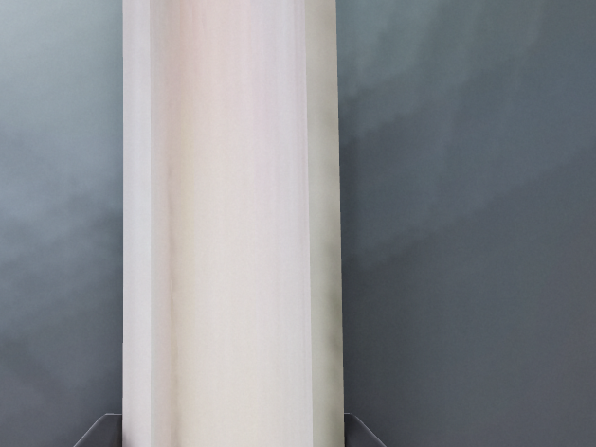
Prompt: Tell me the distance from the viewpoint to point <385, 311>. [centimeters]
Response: Somewhere near 14.9 cm.

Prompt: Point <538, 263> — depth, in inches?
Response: Maybe 6.1 in.

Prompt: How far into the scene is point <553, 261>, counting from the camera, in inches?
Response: About 6.1 in.

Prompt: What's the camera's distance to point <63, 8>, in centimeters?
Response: Its depth is about 15.2 cm.

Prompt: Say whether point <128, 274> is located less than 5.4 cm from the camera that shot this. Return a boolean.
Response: false

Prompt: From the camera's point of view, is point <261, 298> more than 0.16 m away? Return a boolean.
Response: false

